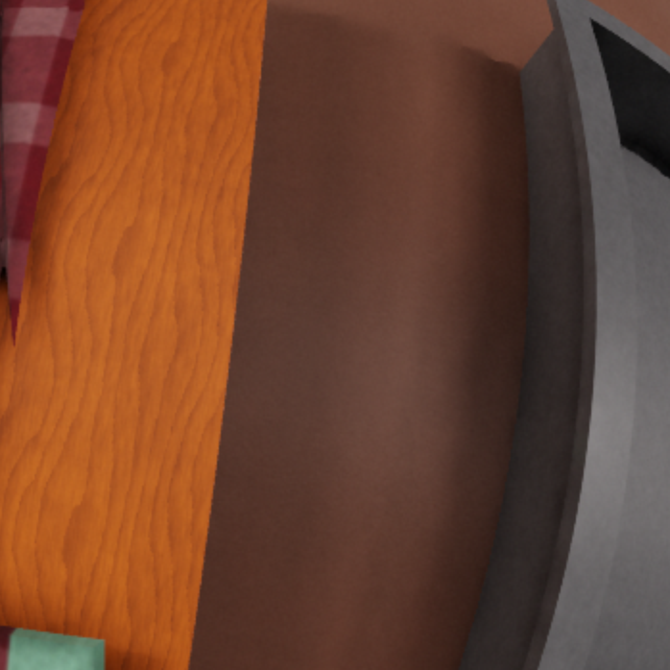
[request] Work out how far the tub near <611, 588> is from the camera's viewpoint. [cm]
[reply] 23.1 cm or so.
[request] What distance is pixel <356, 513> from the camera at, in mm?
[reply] Close to 207 mm.
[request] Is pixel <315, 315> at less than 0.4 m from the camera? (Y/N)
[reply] Y.
